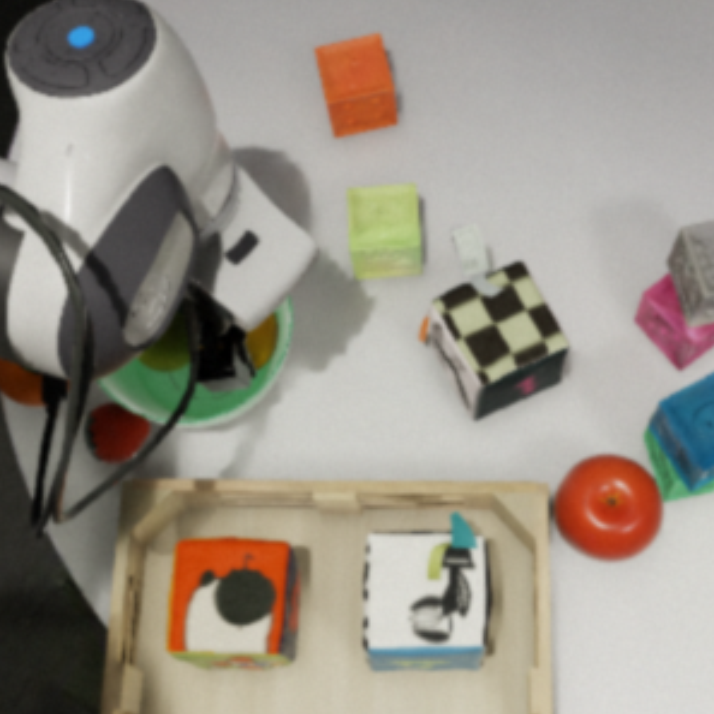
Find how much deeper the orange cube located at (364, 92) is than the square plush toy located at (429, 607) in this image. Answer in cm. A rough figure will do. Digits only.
18

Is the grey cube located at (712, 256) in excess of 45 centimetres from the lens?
Yes.

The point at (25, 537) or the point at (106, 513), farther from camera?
point at (25, 537)

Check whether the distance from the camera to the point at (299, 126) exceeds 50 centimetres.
Yes.

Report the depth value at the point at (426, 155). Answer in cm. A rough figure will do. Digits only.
102

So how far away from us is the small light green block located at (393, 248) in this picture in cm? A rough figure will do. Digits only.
94

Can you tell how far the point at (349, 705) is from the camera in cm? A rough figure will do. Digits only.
87

